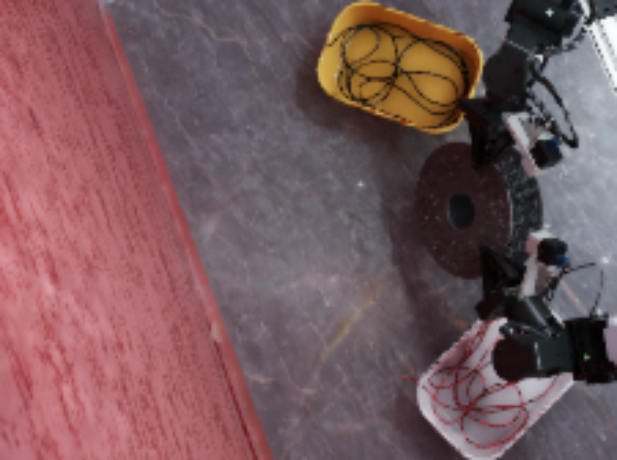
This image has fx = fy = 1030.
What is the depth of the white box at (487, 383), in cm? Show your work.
True size ≈ 16.5 cm
Edges: (449, 346), (530, 426)
Apparent size = √((530 - 449)² + (426 - 346)²) = 114 px
Depth = focal length · true size / apparent size = 1030 · 16.5 / 114 = 149.1 cm
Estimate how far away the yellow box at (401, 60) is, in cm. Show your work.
True size ≈ 16.8 cm
Edges: (381, 117), (418, 16)
Apparent size = √((418 - 381)² + (117 - 16)²) = 108 px
Depth = focal length · true size / apparent size = 1030 · 16.8 / 108 = 160.2 cm
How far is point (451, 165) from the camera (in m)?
1.478
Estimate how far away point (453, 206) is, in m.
1.503
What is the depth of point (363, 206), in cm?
162.8
